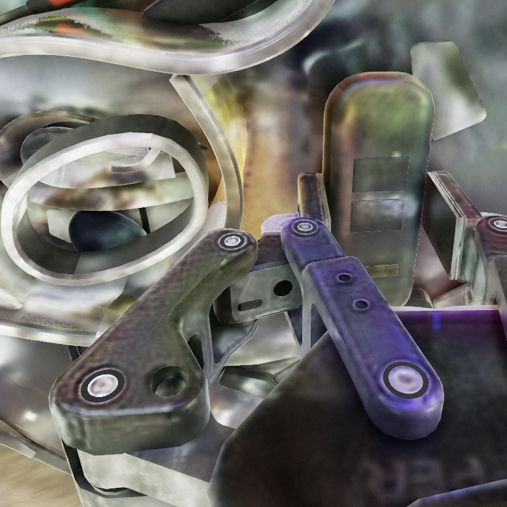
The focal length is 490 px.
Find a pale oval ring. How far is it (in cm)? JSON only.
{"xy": [155, 250], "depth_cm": 18.0}
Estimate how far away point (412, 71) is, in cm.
16.7
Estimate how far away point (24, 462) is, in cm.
29.1
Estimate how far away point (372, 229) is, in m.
0.17
